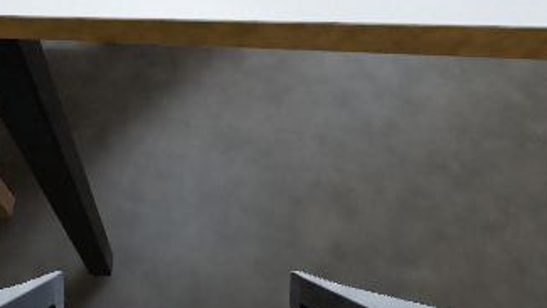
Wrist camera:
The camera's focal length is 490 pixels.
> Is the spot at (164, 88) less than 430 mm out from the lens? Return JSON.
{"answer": false}
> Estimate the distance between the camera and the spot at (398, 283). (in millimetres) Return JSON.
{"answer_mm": 967}
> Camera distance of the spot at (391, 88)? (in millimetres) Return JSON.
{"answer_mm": 1164}
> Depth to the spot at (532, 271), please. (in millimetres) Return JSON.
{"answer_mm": 1032}
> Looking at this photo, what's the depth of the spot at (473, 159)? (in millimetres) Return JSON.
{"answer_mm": 1120}
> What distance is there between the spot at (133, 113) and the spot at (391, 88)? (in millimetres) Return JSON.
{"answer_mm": 568}
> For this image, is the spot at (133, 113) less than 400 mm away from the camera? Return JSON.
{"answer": false}
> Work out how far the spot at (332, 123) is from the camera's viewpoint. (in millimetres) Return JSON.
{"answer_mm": 1093}
